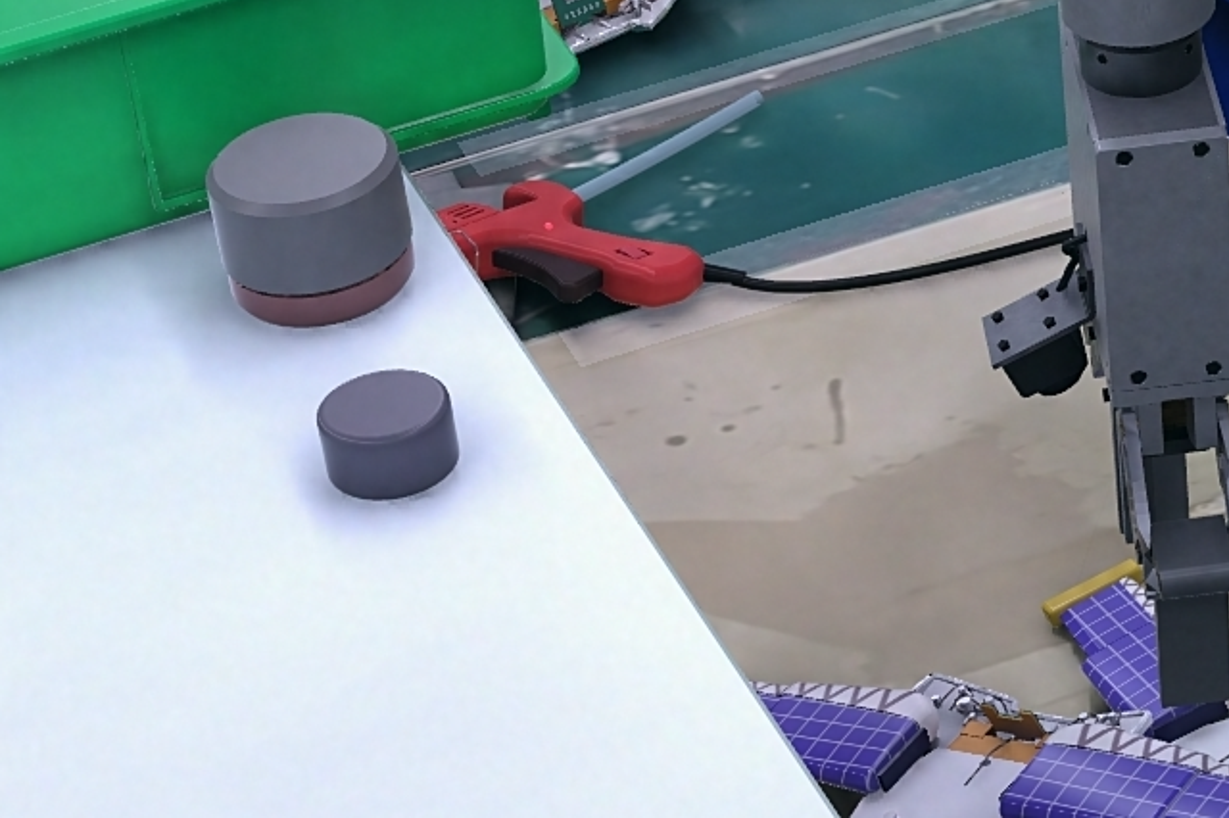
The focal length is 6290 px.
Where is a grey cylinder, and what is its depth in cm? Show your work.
Pixel: (333, 216)
Edge pixels: (217, 239), (407, 201)
Apparent size = sqrt((407 - 217)**2 + (239 - 201)**2) = 194 px
Physical size ~ 5.9 cm
Depth = focal length * physical size / apparent size = 6290 * 5.9 / 194 = 191.3 cm
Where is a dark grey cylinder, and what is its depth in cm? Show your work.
Pixel: (394, 438)
Edge pixels: (322, 448), (454, 421)
Apparent size = sqrt((454 - 322)**2 + (448 - 421)**2) = 135 px
Physical size ~ 3.9 cm
Depth = focal length * physical size / apparent size = 6290 * 3.9 / 135 = 181.7 cm
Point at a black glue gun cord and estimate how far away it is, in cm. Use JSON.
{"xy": [957, 265], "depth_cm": 261.8}
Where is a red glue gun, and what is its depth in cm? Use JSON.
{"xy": [563, 262], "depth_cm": 261.8}
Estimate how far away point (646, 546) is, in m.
1.82
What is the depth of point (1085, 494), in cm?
246.8
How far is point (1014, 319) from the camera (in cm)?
195.1
